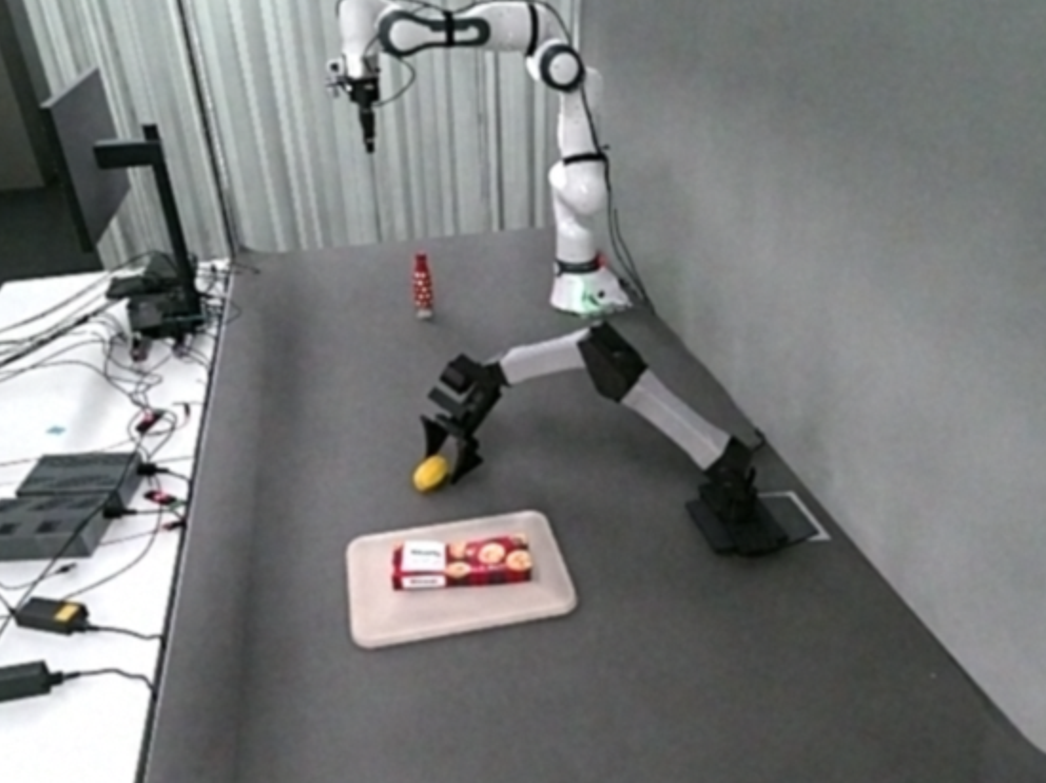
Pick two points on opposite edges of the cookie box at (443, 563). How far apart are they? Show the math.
Real size: about 23.3 cm
Edge pixels: (392, 567), (530, 558)
Apparent size = sqrt((530 - 392)^2 + (567 - 558)^2) = 138 px
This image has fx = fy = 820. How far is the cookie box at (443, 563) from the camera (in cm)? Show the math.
Distance = focal length * real size / apparent size = 820 * 23.3 / 138 = 138.4 cm
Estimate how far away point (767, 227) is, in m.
1.641
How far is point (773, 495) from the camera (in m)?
1.617
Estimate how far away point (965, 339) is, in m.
1.142
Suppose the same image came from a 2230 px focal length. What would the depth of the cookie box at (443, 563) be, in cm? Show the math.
Distance = focal length * real size / apparent size = 2230 * 23.3 / 138 = 376.5 cm
